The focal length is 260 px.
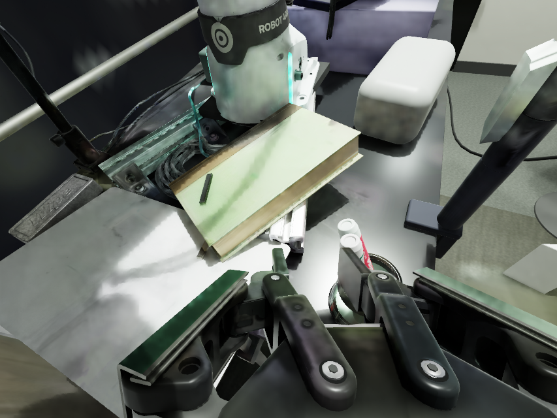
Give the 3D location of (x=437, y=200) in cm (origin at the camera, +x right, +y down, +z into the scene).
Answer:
(21.5, -1.1, 36.5)

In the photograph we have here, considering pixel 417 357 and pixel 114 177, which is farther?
pixel 114 177

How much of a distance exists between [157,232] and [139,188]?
12.3 cm

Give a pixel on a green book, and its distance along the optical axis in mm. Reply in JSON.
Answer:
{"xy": [236, 193], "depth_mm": 301}

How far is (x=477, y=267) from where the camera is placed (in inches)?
49.85

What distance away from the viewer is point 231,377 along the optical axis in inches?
42.44

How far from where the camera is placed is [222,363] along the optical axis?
10.2cm

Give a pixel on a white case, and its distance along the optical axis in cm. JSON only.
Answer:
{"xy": [397, 77], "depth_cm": 38.1}

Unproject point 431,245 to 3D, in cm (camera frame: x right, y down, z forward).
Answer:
(18.6, 4.5, 32.6)

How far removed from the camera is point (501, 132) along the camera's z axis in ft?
0.713

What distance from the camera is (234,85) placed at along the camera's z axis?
379 mm

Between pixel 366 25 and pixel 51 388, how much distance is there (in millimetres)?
1064

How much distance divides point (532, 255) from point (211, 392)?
144.7cm

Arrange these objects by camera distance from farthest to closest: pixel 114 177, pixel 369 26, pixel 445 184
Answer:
pixel 445 184, pixel 369 26, pixel 114 177

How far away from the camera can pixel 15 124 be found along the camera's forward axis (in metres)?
0.736

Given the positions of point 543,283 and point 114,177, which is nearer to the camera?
point 114,177

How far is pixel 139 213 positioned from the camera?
0.348m

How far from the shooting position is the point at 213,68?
1.281 feet

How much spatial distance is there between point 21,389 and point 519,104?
91.1 centimetres

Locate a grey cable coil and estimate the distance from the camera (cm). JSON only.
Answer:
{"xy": [172, 157], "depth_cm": 41.8}
